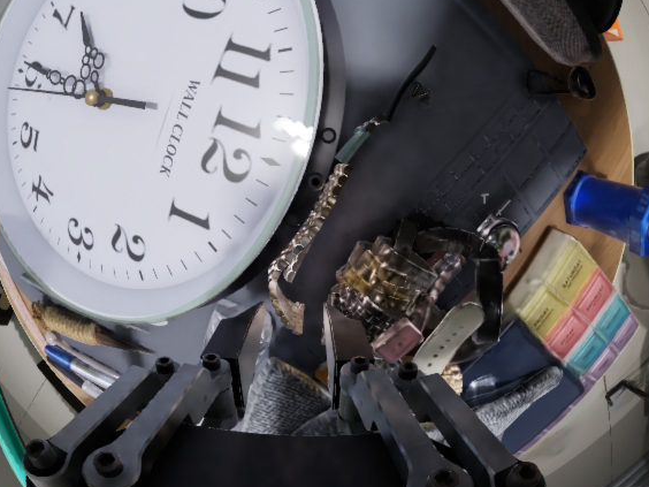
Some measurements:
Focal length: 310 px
Which of these is closer to the viewer: the spot at (143, 413) or the blue cylinder at (595, 196)? Answer: The spot at (143, 413).
In this picture, how far from the camera is the spot at (478, 199)? Roughly is fine. Answer: 6 inches.
So how far away from us is the metal watch bracelet at (295, 312) in this picture? Roughly is fine. Answer: 6 inches.
Please report the distance between the lens and the spot at (346, 190). Roughly is fine. Answer: 6 inches.
From the camera, how far is the colourful pill organizer at (585, 297)? Roughly is fine. Answer: 6 inches.
Guess how far the spot at (406, 198) is from the lens. Roughly is fine. Answer: 6 inches.
